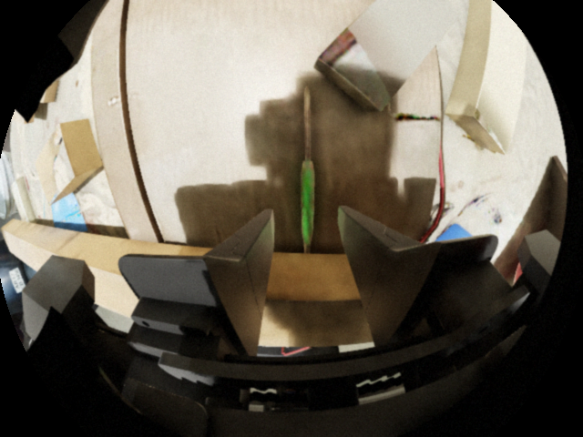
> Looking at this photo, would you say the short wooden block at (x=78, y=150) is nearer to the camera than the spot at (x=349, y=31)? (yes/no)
No.
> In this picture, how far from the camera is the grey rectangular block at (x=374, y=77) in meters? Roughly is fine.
0.08 m.
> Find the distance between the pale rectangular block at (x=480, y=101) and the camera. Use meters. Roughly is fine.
0.08 m.
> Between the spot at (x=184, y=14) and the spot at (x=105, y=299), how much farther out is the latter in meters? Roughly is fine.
0.05 m.
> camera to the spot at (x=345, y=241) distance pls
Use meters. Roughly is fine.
0.10 m.
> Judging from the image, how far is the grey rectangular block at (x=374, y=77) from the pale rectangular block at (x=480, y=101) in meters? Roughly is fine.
0.09 m.
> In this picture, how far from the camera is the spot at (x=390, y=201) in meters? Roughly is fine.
0.13 m.
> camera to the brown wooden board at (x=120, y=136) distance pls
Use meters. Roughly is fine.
0.10 m.
